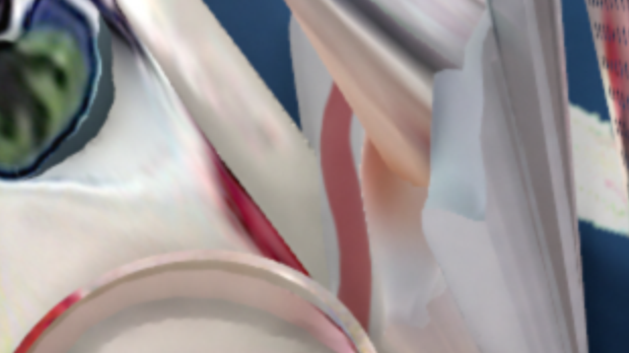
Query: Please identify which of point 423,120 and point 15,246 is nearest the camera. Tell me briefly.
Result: Point 423,120 is closer to the camera.
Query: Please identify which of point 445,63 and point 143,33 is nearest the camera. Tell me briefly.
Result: Point 445,63 is closer to the camera.
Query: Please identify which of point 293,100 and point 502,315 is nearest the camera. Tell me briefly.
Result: Point 502,315 is closer to the camera.
